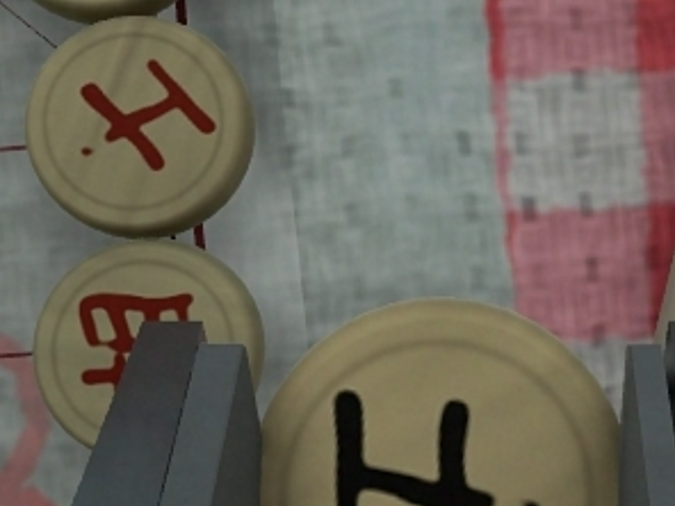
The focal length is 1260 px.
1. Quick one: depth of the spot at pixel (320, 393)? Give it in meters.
0.09
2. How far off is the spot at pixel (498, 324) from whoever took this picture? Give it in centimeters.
9
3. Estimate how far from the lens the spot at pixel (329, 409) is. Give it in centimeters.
9
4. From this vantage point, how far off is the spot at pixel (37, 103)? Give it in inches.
6
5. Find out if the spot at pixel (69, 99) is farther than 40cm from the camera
No
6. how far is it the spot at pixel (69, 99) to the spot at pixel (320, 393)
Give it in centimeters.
8
